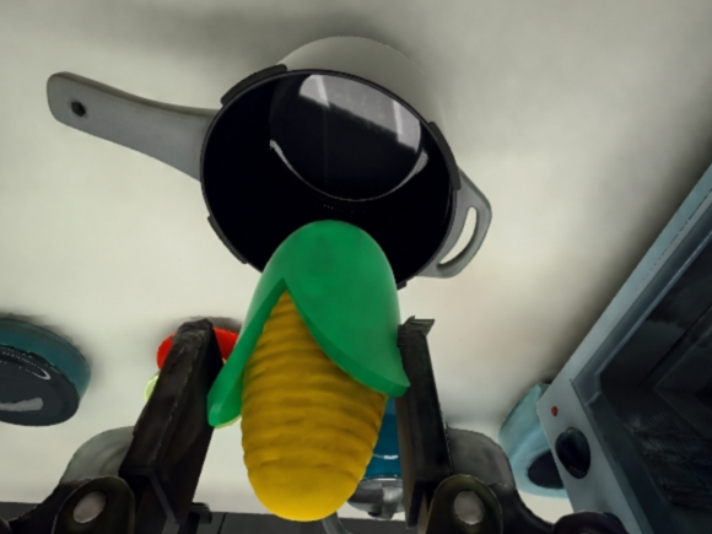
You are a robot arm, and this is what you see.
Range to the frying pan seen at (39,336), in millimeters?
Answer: approx. 351 millimeters
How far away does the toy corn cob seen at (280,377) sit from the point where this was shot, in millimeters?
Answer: approx. 96 millimeters
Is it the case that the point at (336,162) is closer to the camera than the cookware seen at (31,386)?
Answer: yes
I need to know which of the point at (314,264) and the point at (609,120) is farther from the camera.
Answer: the point at (609,120)
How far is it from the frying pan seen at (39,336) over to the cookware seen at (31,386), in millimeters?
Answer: approx. 40 millimeters
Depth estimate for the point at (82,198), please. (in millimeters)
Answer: approx. 285 millimeters
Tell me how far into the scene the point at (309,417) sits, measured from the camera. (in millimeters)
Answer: approx. 92 millimeters
